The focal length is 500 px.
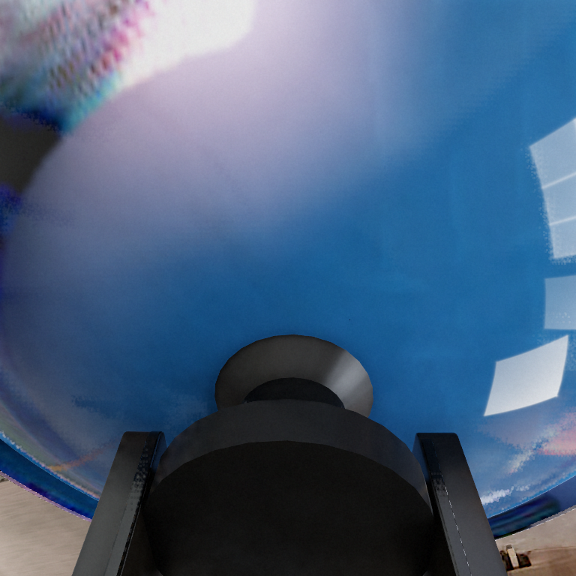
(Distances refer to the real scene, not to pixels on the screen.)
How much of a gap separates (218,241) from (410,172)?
0.04m

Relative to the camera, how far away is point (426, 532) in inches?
2.96

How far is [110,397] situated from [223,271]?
0.147 ft

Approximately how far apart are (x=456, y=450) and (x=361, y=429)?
0.073 feet

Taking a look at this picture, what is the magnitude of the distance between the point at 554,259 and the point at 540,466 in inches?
2.84

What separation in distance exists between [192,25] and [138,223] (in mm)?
36

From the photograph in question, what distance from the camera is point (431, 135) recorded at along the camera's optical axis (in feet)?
0.29

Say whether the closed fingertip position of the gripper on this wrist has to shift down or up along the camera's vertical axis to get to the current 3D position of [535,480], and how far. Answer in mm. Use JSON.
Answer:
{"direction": "down", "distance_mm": 25}

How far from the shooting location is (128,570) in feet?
0.23

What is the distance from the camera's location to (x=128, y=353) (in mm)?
106

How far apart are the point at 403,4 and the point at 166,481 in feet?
0.28

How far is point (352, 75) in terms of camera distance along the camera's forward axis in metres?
0.09

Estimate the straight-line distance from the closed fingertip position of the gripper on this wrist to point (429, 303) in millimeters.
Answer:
40

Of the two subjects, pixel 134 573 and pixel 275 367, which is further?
pixel 275 367

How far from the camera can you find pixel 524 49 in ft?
0.29

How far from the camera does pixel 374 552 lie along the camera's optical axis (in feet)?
0.25

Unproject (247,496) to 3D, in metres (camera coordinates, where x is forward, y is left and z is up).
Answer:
(0.071, 0.006, -0.029)

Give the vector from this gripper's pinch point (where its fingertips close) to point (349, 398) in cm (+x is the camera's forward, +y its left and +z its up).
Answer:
(0.4, -1.2, 1.0)

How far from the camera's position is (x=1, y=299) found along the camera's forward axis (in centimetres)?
11.3

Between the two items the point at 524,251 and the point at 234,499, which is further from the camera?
the point at 524,251

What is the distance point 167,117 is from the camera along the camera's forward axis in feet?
0.29

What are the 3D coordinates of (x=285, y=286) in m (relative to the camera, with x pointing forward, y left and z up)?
(0.095, 0.000, 0.000)

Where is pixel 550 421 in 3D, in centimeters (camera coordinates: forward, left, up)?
(12.4, -6.5, -3.3)

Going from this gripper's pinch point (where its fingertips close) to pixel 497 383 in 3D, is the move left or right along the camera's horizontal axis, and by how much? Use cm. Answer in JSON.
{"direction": "right", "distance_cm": 4.6}
